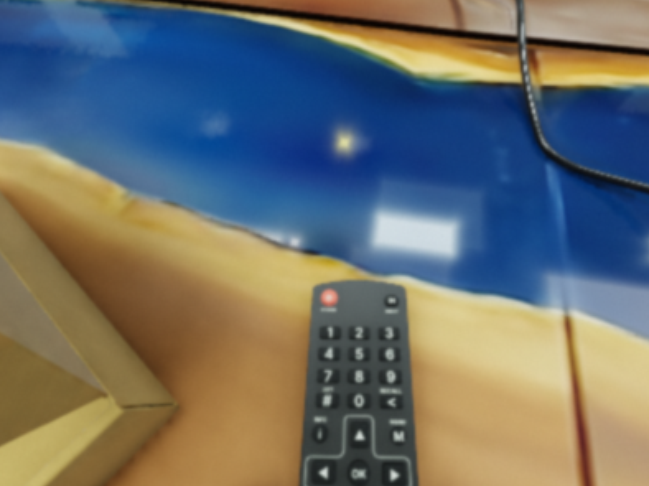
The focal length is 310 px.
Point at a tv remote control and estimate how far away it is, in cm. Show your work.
Location: (346, 383)
Opposite edges: (299, 467), (417, 467)
Span in pixels = 417 - 299 = 118 px
Physical span ≈ 4.8 cm
Depth = focal length · physical span / span in pixels = 310 · 4.8 / 118 = 12.6 cm
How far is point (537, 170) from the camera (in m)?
0.211
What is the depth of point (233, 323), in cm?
16.8
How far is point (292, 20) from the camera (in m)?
0.282
